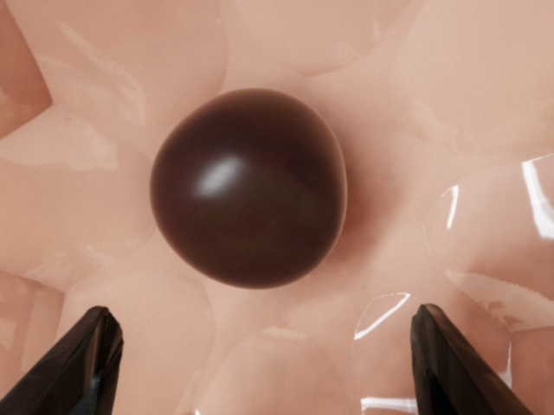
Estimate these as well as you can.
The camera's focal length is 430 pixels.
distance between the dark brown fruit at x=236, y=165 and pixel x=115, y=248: 0.082 metres.
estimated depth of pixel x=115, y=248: 0.162 metres.
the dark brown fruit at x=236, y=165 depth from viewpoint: 0.103 metres.
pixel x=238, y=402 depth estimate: 0.171 metres.
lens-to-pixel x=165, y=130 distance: 0.155 metres.
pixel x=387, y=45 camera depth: 0.141 metres.
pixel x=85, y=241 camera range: 0.156 metres.
